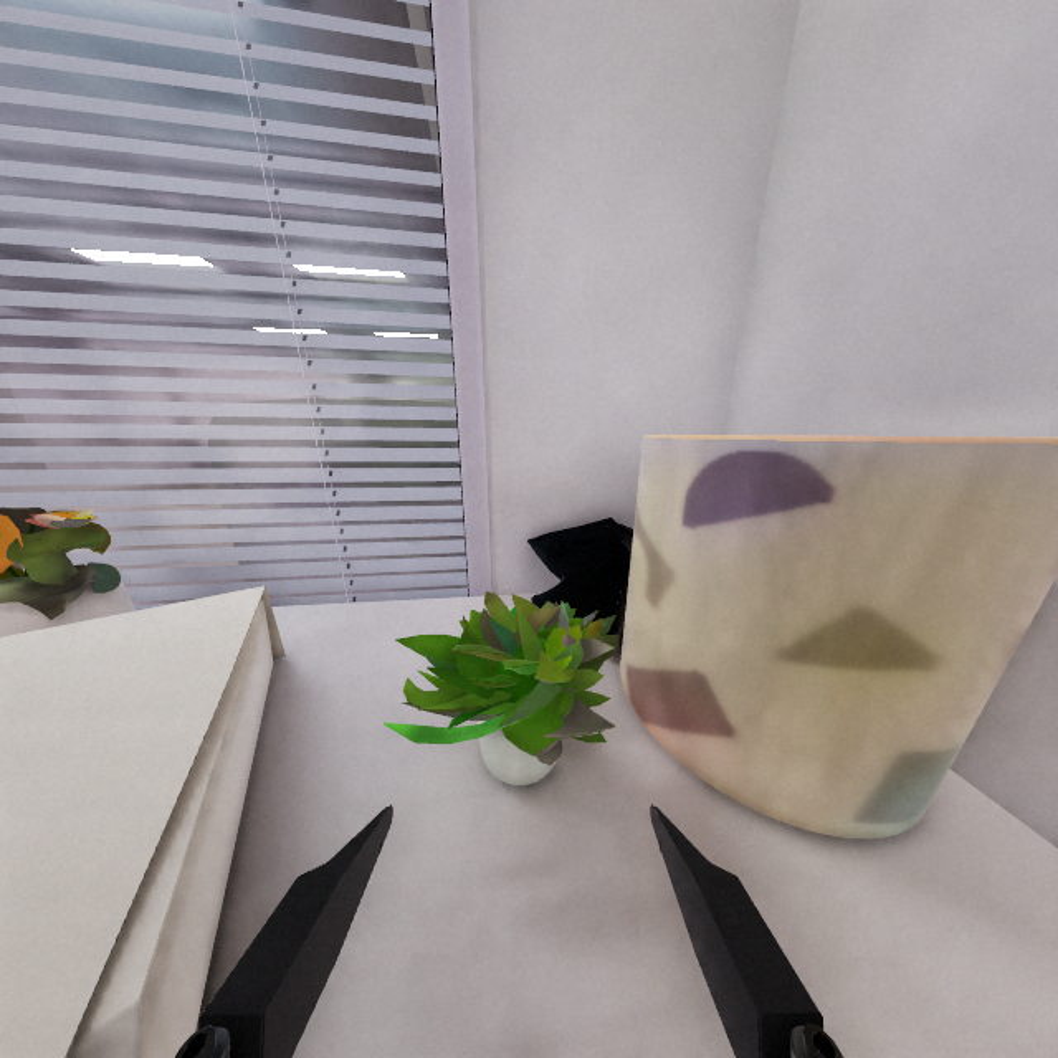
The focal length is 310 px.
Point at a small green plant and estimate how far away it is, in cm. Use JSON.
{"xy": [508, 673], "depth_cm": 16.2}
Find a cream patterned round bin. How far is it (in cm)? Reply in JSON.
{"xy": [838, 686], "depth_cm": 13.1}
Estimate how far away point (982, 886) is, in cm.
13.7
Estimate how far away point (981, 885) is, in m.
0.14
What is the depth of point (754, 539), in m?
0.13
